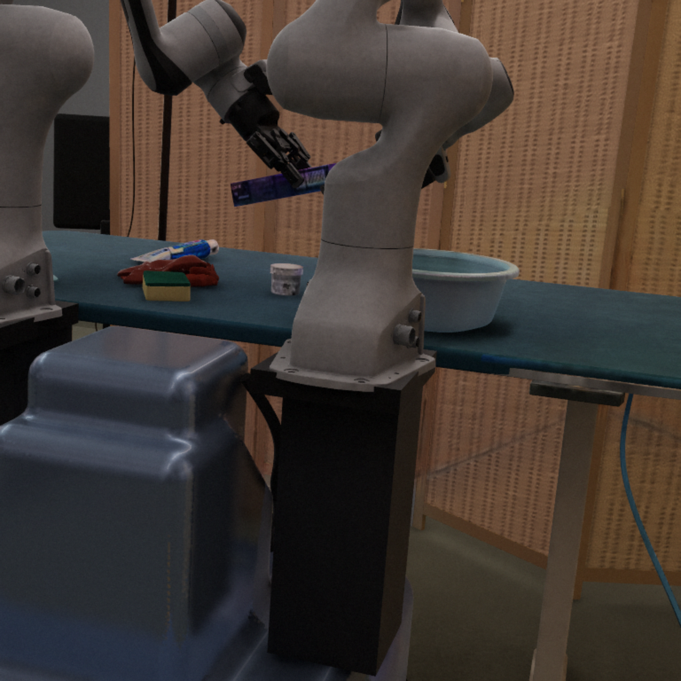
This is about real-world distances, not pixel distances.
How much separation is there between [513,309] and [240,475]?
0.670 m

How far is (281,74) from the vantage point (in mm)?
1117

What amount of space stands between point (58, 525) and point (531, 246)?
61.26 inches

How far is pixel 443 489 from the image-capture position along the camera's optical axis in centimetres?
269.7

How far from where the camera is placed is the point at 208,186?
2864mm

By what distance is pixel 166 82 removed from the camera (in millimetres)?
1581

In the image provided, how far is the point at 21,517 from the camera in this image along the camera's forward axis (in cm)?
113.2

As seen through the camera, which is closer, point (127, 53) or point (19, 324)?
point (19, 324)

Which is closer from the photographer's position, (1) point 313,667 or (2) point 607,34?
(1) point 313,667

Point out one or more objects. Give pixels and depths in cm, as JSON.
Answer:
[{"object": "purple toothpaste box", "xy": [258, 186], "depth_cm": 169.1}, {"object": "small white jar", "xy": [286, 284], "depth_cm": 169.1}, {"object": "sponge", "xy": [176, 288], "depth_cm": 158.2}]

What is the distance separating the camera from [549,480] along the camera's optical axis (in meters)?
2.440

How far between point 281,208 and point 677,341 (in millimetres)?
1454

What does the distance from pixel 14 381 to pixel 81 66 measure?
404mm

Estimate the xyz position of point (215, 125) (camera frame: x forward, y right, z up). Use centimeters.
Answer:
(282.1, -34.7, 59.4)

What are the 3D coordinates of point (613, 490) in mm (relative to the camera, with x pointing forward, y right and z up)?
(2372, 634, -349)

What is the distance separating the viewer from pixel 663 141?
7.176ft

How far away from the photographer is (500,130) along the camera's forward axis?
2443 millimetres
